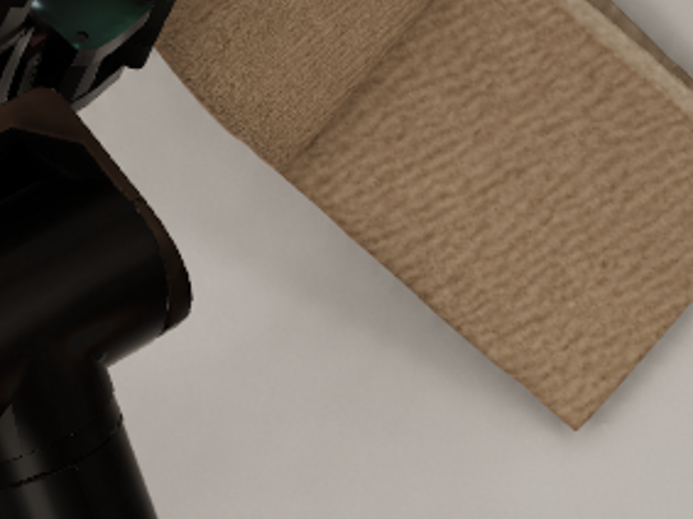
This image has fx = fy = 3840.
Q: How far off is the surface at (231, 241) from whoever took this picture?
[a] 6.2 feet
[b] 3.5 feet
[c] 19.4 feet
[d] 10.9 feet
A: [a]
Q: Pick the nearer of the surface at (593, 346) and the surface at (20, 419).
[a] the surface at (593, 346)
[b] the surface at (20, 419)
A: [b]
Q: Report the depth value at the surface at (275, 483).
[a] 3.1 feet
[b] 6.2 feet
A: [b]
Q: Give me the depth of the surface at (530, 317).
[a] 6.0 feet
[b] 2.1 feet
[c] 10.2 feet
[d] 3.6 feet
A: [a]
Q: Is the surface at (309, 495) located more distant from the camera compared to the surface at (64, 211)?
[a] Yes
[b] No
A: [a]
